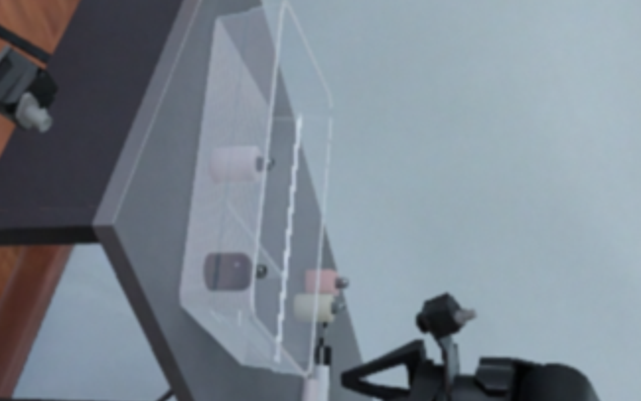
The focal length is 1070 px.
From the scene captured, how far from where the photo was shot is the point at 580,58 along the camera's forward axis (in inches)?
82.11

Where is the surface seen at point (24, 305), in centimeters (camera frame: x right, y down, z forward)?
(-53.2, 18.9, 188.4)

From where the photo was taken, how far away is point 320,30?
2.330 meters

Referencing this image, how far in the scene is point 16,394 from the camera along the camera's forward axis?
175.4 centimetres

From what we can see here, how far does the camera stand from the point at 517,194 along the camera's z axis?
186.4 centimetres

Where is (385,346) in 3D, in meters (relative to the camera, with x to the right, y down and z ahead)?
(0.098, 0.226, 1.683)

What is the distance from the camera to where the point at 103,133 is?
80.8cm

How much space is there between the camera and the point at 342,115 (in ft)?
6.919

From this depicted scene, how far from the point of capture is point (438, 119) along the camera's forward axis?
204.3cm

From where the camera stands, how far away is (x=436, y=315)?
86.4 centimetres

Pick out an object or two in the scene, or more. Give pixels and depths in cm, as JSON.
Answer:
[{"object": "clear plastic tray", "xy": [265, 72], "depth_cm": 87.4}]
